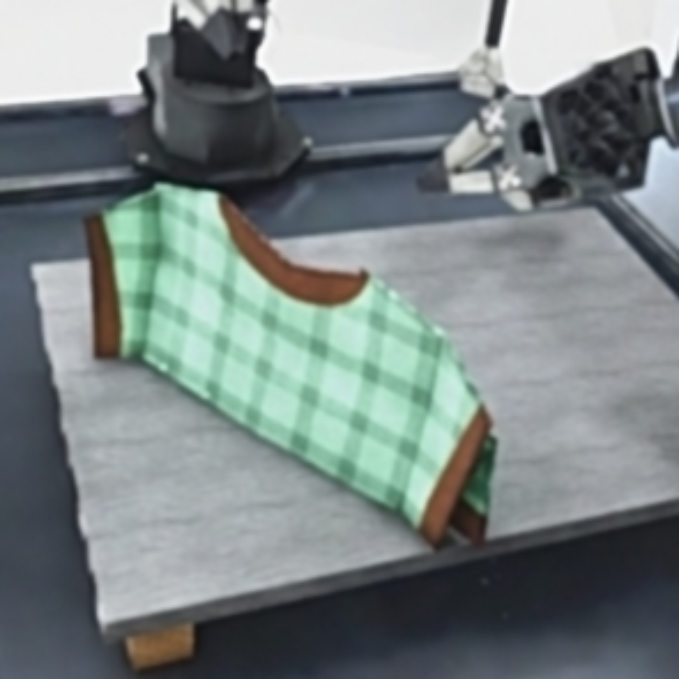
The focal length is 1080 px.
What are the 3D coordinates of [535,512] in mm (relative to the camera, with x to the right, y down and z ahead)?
(138, 121, 761)

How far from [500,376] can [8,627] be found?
410 mm

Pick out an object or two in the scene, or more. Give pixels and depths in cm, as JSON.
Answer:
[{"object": "board", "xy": [206, 528], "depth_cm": 72.3}]

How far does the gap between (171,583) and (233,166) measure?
0.60 metres

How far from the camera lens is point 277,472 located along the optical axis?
0.77 m

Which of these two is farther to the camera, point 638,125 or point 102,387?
point 102,387

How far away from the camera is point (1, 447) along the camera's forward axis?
2.880ft

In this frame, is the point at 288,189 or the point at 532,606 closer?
the point at 532,606

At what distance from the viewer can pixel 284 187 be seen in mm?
1229

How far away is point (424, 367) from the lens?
68.6 cm

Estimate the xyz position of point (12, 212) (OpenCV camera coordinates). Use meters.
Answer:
(-0.339, -0.132, 1.136)

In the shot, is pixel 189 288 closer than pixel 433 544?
No

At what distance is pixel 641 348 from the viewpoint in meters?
0.92

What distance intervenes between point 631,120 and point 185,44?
0.70m

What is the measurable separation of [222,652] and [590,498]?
0.917ft

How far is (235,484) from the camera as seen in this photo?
75.5 centimetres

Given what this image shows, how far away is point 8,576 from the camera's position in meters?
0.78

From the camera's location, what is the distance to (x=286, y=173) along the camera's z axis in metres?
1.20
